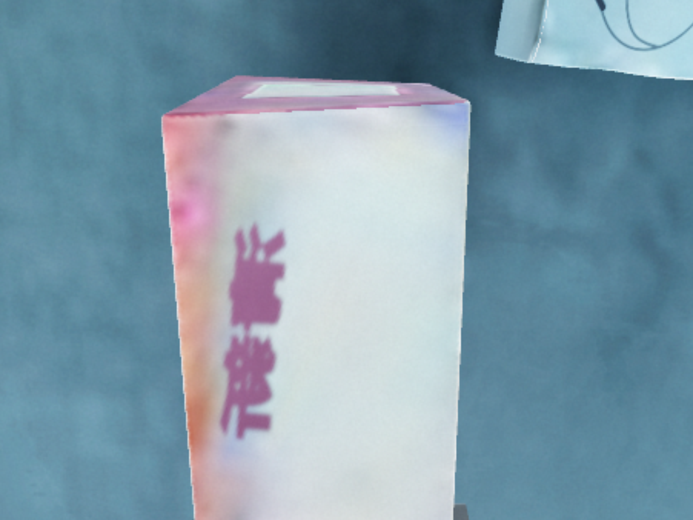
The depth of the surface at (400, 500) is 13.6 cm.
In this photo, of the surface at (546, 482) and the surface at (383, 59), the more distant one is the surface at (546, 482).
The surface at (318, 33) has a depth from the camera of 28.6 cm.
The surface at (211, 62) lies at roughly 28.9 cm from the camera.
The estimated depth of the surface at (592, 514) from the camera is 33.5 cm.
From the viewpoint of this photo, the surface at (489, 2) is 28.1 cm away.
